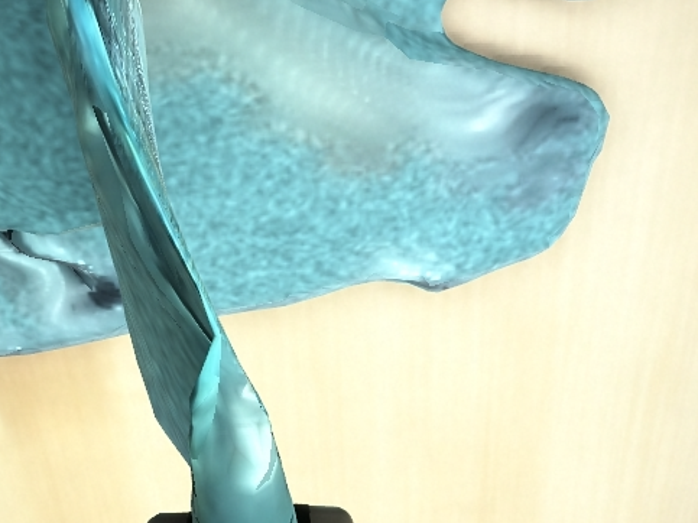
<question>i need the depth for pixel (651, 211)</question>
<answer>244 millimetres</answer>
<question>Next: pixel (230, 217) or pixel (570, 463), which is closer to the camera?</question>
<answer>pixel (230, 217)</answer>
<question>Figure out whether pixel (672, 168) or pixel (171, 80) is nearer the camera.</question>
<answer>pixel (171, 80)</answer>
